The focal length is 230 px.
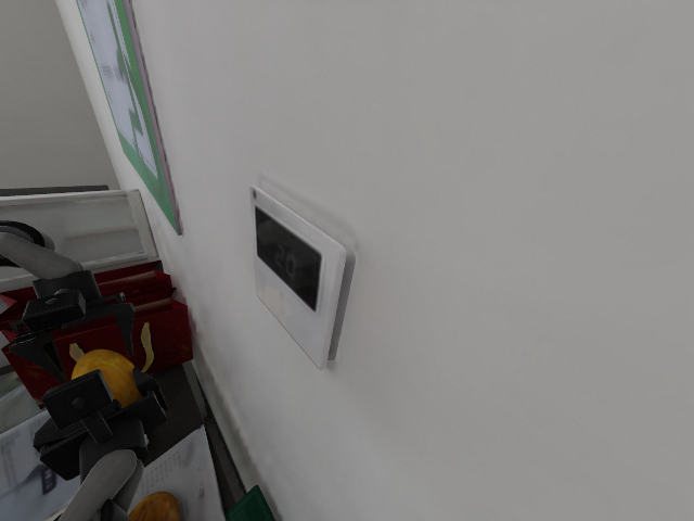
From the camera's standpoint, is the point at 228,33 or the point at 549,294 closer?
the point at 549,294

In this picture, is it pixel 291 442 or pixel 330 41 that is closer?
pixel 330 41

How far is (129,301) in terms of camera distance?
1.895 ft

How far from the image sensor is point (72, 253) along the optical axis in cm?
58.3

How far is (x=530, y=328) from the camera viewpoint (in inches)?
2.38

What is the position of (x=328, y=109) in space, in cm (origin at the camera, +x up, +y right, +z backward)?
(5.9, -0.7, -9.0)

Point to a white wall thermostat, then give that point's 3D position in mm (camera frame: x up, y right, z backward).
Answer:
(296,292), at (-18, -29, -131)

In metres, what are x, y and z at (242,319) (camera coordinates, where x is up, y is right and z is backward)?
(-0.068, -0.121, -0.266)

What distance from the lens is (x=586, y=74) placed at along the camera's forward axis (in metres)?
0.043

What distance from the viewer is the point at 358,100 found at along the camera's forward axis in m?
0.079

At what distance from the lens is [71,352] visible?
1.562 ft

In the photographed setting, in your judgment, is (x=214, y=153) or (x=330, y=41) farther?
(x=214, y=153)

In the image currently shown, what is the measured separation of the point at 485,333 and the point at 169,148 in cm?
38.8

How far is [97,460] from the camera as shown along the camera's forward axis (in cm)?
25.8

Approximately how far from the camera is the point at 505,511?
0.081 meters

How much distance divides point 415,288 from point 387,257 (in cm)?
1.5

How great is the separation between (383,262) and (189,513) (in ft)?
2.146

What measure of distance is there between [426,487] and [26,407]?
0.832 metres
